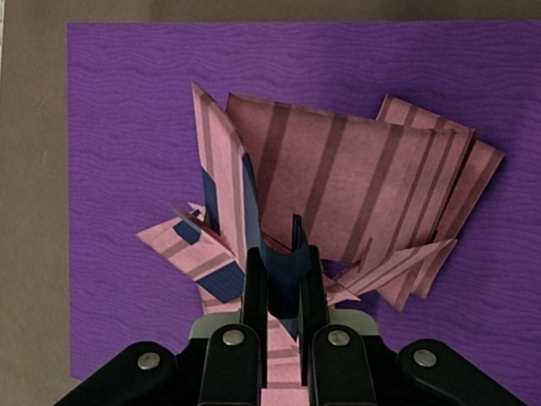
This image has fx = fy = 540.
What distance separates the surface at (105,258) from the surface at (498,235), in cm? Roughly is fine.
My estimate is 36 cm.
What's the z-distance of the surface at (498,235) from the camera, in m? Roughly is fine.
Around 0.36 m.
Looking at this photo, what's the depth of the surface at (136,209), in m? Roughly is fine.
Roughly 0.50 m.
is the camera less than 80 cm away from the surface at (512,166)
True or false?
true
